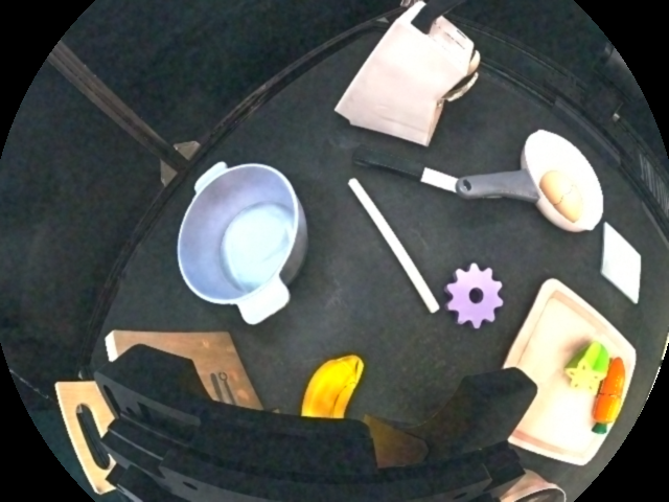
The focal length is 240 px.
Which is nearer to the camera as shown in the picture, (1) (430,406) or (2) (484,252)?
(1) (430,406)

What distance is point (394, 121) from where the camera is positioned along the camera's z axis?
208mm

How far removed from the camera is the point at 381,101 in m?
0.191

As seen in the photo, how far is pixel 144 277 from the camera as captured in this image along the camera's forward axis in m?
0.252

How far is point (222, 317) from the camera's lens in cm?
21.4

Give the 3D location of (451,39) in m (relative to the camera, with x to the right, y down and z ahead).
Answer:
(0.092, -0.166, 0.119)

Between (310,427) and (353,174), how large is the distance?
0.226 m

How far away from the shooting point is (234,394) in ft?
0.525

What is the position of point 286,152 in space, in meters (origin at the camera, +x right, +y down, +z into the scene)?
(-0.055, -0.114, 0.255)

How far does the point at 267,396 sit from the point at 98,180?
1.032 ft

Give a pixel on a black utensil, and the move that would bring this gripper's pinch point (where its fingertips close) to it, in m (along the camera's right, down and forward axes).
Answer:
[360,155], offset (0.034, -0.201, 0.093)

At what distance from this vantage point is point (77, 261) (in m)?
0.195

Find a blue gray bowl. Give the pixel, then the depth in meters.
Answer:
[259,212], 0.235 meters

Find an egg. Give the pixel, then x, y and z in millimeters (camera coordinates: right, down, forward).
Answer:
(569, 204), at (215, -43, 140)

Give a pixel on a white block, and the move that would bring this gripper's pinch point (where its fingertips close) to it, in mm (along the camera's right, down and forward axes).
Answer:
[406, 76], offset (66, -247, 23)

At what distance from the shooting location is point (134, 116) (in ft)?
0.532

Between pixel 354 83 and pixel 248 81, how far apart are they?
0.190 metres

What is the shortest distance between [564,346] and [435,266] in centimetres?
16.4

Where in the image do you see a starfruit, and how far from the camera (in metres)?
[577, 368], 0.114 metres

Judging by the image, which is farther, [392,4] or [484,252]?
[392,4]

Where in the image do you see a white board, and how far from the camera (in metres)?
[603,272], 0.141 metres

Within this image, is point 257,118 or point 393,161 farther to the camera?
point 257,118

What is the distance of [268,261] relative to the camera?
218 millimetres
